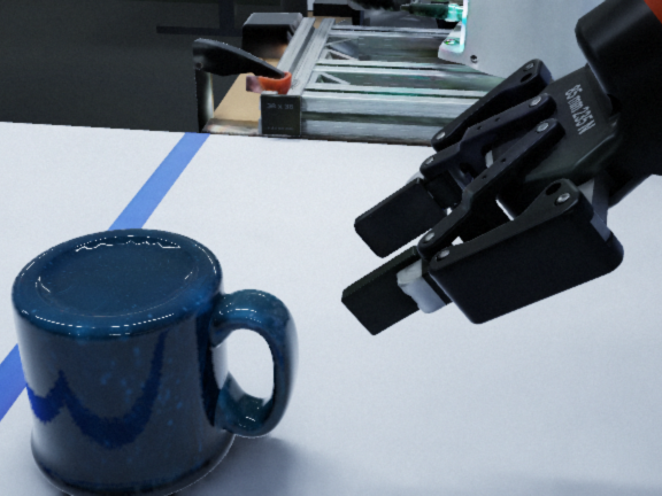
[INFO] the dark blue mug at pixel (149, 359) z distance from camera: 15 in
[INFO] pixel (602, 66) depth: 12 in
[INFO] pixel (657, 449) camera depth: 17 in
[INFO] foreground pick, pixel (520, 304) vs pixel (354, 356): pixel (520, 304)
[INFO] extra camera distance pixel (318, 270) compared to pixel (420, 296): 11 in
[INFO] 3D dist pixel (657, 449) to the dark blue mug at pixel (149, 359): 10 in
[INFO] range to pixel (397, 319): 14 in
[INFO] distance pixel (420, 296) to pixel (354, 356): 7 in
